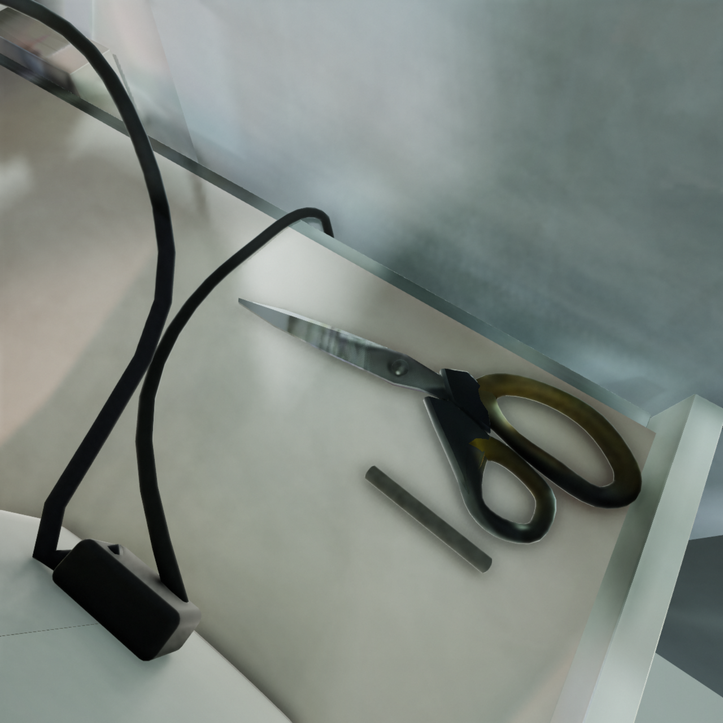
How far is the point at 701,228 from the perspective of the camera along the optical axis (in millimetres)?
175

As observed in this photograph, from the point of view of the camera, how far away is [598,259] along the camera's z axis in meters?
0.211

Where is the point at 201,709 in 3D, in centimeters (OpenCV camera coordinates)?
(-4.0, 8.7, 11.8)

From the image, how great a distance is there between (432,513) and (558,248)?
13.3 cm

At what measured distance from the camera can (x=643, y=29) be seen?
0.465ft

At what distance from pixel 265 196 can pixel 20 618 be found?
0.288 metres

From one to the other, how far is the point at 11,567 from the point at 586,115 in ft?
0.731

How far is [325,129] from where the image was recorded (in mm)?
248

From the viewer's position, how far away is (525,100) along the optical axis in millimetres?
177

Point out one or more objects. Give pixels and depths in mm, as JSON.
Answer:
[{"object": "black cord", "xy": [46, 540], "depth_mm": 131}, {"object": "dark grey rod", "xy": [462, 543], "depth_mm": 190}]

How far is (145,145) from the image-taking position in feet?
0.550

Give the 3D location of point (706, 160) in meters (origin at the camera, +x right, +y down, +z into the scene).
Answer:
(0.115, -0.067, 0.158)

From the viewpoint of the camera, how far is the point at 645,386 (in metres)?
0.254

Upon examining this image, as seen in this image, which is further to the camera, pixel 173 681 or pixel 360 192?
pixel 360 192

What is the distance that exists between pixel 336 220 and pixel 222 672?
244mm

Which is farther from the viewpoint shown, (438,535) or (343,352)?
(343,352)

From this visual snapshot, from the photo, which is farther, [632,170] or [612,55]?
[632,170]

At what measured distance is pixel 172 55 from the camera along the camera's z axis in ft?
0.901
